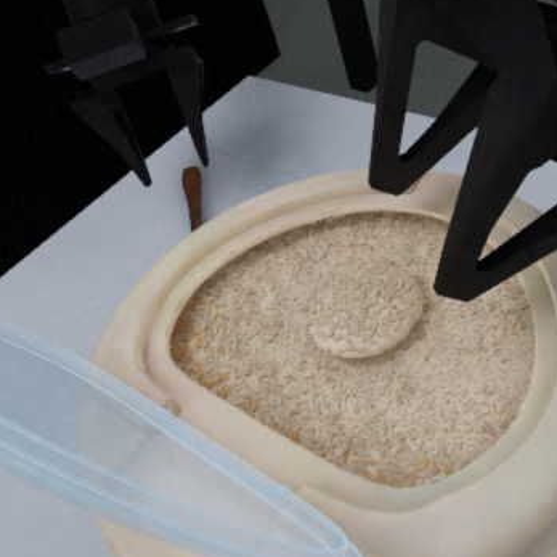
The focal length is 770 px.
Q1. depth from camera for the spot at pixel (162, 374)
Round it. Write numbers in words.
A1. Thirty centimetres

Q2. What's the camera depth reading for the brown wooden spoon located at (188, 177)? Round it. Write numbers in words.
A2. Sixty-five centimetres

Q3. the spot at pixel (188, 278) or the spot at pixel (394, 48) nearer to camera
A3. The spot at pixel (394, 48)

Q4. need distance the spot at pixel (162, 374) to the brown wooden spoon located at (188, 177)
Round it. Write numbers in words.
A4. Thirty-seven centimetres

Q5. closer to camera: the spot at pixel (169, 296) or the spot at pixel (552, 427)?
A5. The spot at pixel (552, 427)

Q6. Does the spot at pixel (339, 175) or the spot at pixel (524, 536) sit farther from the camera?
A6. The spot at pixel (339, 175)

